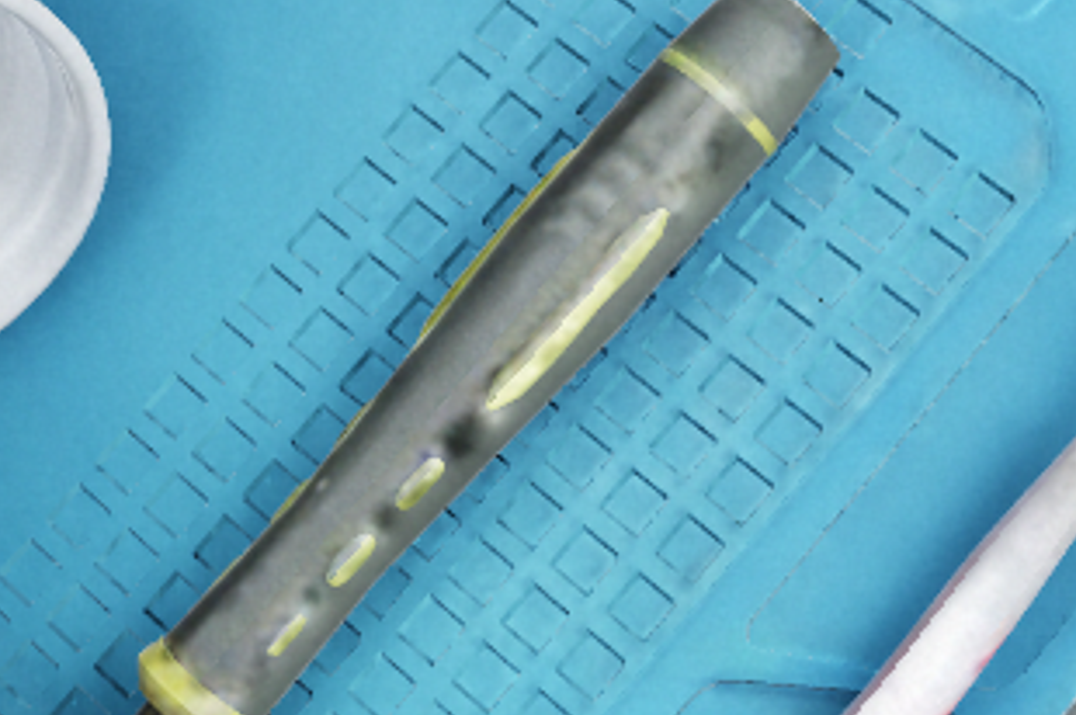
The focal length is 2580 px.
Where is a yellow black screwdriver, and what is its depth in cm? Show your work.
Position in the image: (598, 255)
Endpoints: (357, 413), (454, 498)
Apparent size = √((454 − 357)² + (498 − 413)²) = 129 px
Real size ≈ 1.3 cm
Distance = focal length × real size / apparent size = 2580 × 1.3 / 129 = 26.0 cm
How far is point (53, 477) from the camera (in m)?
0.286
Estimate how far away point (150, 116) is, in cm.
29.6
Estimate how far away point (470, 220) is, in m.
0.286
